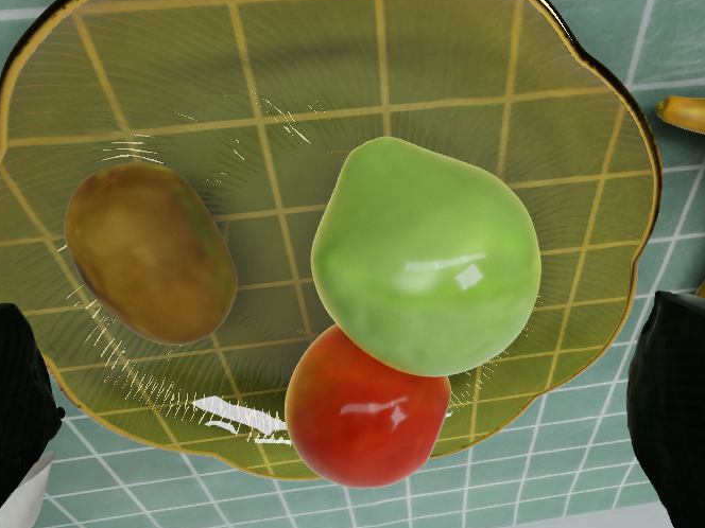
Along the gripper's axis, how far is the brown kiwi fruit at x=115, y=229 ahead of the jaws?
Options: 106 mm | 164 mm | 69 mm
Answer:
69 mm
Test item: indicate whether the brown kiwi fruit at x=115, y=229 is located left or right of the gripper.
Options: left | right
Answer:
left
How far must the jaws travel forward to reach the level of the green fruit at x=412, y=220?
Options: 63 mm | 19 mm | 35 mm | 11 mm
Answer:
63 mm
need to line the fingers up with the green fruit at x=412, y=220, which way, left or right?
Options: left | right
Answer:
right
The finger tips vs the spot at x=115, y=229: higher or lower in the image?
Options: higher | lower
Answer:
lower
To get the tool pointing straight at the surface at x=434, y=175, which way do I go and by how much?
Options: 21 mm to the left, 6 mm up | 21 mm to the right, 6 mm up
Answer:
21 mm to the right, 6 mm up
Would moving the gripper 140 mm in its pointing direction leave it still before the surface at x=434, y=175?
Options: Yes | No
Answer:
No
